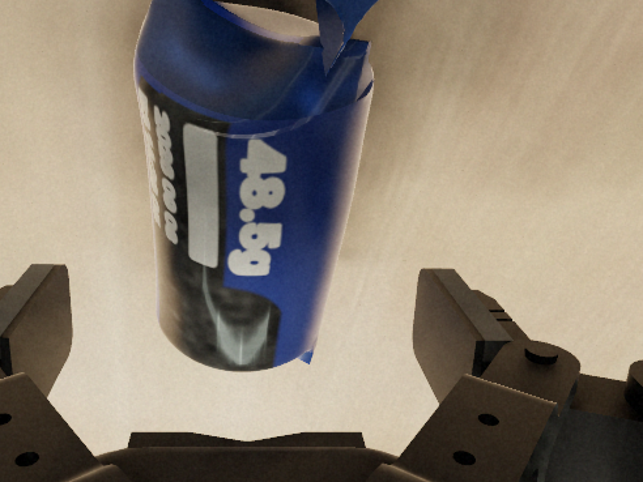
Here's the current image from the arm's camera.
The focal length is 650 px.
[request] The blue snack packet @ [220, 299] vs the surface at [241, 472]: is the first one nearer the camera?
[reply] no
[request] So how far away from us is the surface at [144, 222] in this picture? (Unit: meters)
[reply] The surface at [144, 222] sits about 0.184m away.
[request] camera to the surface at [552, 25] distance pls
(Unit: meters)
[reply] It's 0.149m away.
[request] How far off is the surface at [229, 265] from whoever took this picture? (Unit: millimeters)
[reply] Close to 133mm.
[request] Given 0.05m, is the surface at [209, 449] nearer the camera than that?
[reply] no
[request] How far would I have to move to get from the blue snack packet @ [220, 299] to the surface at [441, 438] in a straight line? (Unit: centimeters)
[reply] My estimate is 7.4cm.
